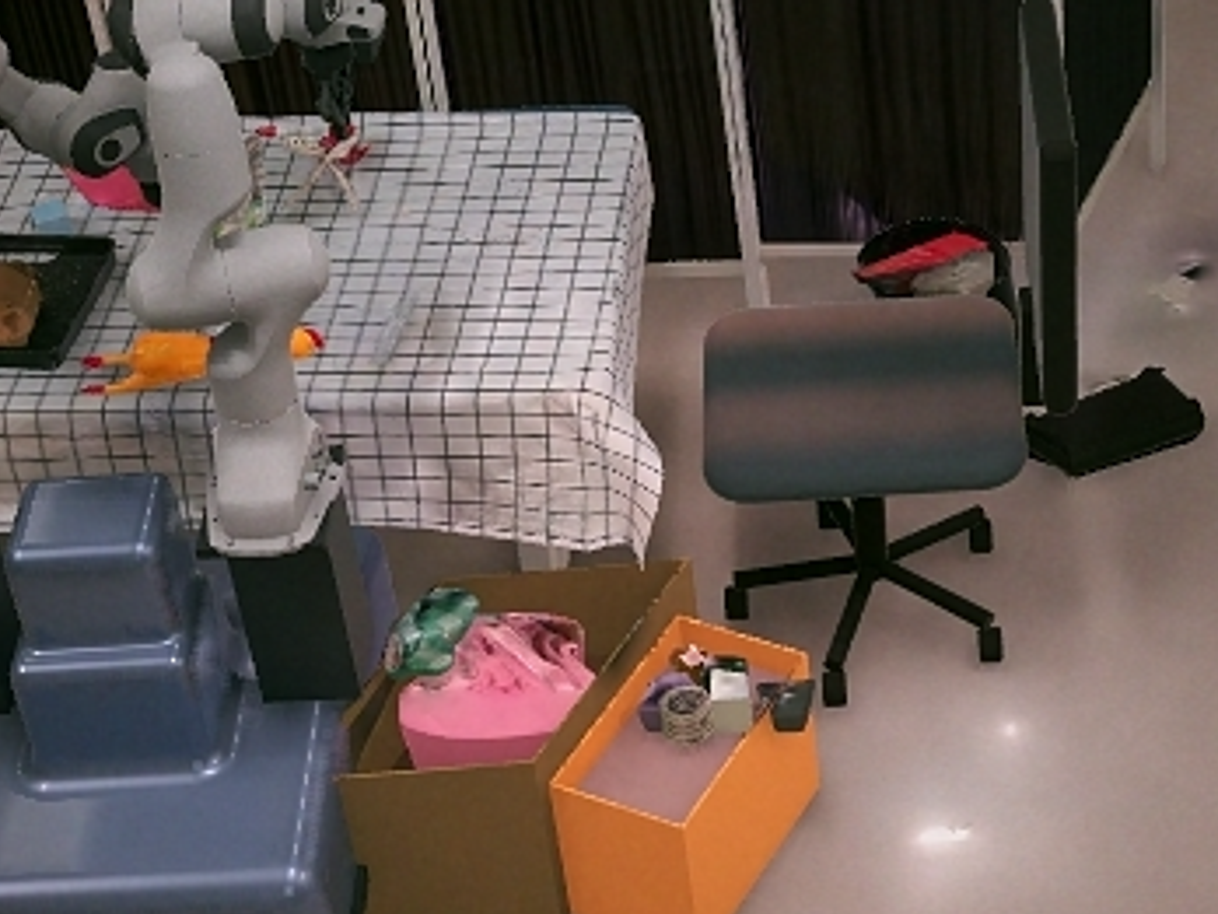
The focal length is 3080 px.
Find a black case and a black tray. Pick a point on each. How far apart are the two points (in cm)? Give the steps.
Black case: pixel (1139, 404), depth ≈ 504.1 cm
Black tray: pixel (82, 274), depth ≈ 451.3 cm
Difference across the image ≈ 163.7 cm
Depth difference = 504.1 − 451.3 = 52.8 cm
Distance = √(difference across the image² + depth difference²) = √(163.7² + 52.8²) = 172.0 cm
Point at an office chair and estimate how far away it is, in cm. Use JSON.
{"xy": [939, 411], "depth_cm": 447.0}
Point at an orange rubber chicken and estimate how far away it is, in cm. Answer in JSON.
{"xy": [148, 365], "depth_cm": 426.5}
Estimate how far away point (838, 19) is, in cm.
491.5
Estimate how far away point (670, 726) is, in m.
4.30
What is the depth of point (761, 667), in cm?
443.4
